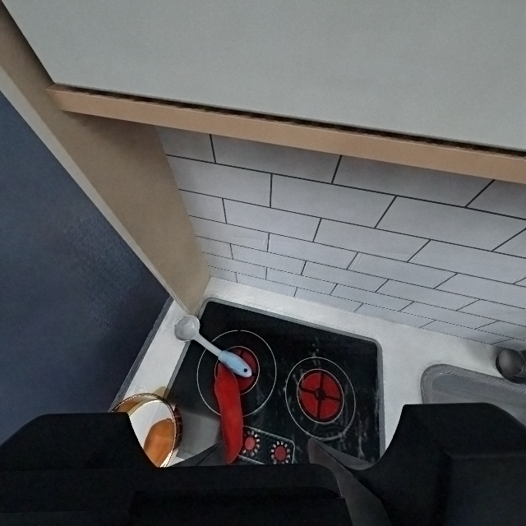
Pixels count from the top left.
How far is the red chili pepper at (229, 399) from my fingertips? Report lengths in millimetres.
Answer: 147 mm, roughly.
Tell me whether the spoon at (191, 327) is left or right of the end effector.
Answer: My answer: left.
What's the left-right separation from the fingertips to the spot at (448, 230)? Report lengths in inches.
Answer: Probably 6.0 in to the right.
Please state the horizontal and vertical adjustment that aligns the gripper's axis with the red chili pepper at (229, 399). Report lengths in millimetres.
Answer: Move the gripper 41 mm to the left and 77 mm down.
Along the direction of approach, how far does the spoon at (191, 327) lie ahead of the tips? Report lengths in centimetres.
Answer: Roughly 19.8 cm.
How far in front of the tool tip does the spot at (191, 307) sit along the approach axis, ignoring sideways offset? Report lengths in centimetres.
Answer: Approx. 20.3 cm.
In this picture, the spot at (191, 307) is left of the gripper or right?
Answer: Left, no doubt.
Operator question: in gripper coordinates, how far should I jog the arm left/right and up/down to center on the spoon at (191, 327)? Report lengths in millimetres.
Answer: To line the gripper up with the spoon at (191, 327) in its own frame, it should move 108 mm to the left and 27 mm down.
